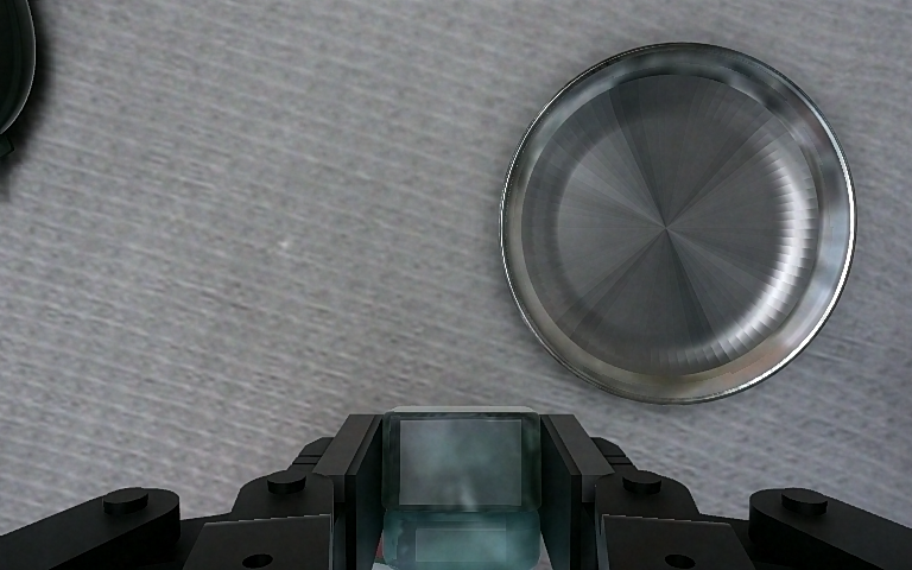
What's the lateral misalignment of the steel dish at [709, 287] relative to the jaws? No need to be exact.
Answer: 4 inches to the right
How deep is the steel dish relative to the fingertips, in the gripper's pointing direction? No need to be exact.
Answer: Approximately 5 inches
